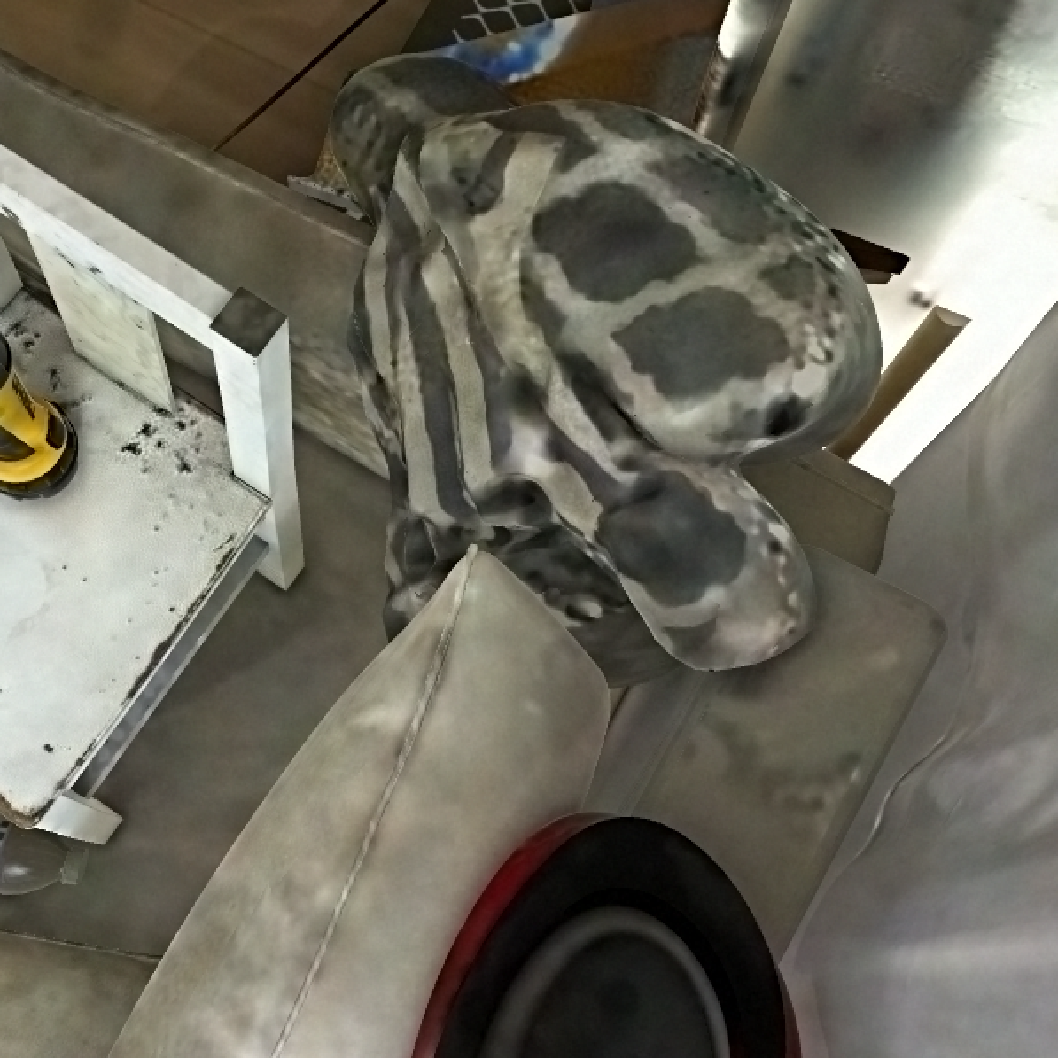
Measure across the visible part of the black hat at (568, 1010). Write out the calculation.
Actual size ≈ 17.6 cm
Opposite edges: (451, 1010), (783, 1010)
Size in pixels = 783 - 451 = 332 px
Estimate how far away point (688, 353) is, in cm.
83.9
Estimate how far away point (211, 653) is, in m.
1.20
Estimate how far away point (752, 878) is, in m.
0.82
